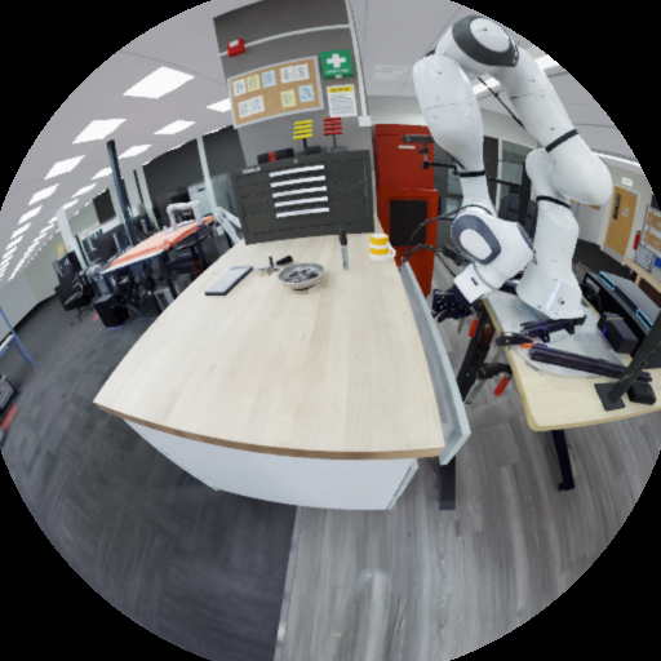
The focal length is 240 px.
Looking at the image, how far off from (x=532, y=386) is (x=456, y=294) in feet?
0.909

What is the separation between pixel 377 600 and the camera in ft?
1.707

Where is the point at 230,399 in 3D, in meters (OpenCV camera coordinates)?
(-0.185, 0.127, 0.409)

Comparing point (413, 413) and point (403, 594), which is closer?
point (413, 413)

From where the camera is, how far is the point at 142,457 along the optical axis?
1096 millimetres

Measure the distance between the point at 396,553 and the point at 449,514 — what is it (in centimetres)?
29.8

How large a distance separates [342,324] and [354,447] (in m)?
0.294

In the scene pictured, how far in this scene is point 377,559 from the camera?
68.3cm

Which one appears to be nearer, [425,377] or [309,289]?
[425,377]

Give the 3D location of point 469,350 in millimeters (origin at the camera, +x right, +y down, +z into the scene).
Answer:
(534, 77, 825)

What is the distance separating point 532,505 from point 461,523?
41.6 centimetres

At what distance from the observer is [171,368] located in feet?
1.601

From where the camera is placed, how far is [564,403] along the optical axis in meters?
0.293

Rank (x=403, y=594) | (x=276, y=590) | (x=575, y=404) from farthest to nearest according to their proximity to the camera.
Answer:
(x=276, y=590) > (x=403, y=594) > (x=575, y=404)

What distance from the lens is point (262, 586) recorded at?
1.940 feet

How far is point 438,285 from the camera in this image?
2346 millimetres

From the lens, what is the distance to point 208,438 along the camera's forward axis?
353mm
